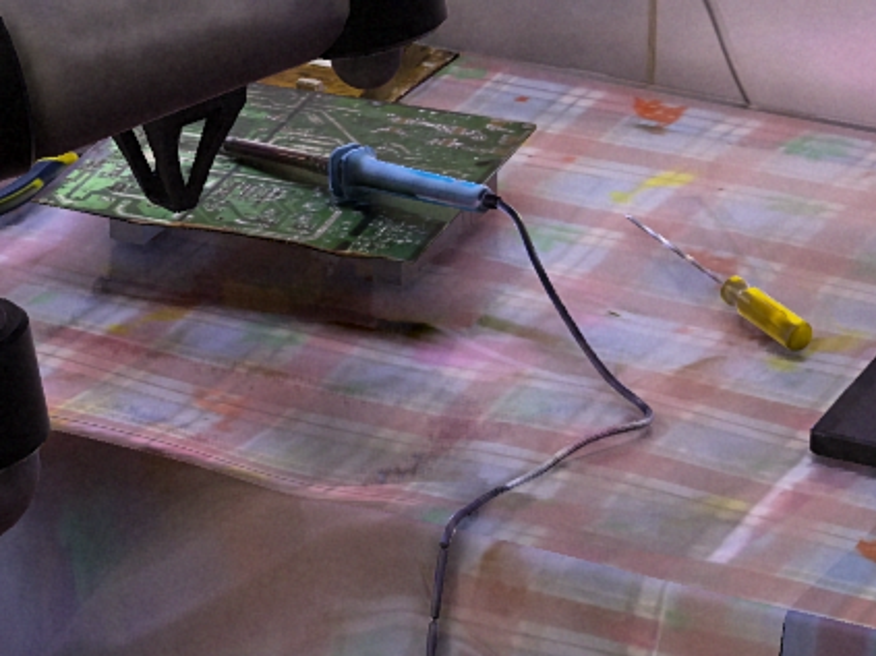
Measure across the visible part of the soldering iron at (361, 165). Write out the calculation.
Physical size ≈ 3.1 cm
Edge pixels: (358, 196), (364, 146)
Apparent size = √((364 − 358)² + (196 − 146)²) = 50 px
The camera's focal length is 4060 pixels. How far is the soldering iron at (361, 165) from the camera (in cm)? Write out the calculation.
Depth = focal length × physical size / apparent size = 4060 × 3.1 / 50 = 251.7 cm
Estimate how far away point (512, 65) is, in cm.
282.2
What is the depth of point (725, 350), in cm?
243.6
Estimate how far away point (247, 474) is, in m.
2.270
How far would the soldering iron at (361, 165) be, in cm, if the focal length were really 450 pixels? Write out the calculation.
Depth = focal length × physical size / apparent size = 450 × 3.1 / 50 = 27.9 cm
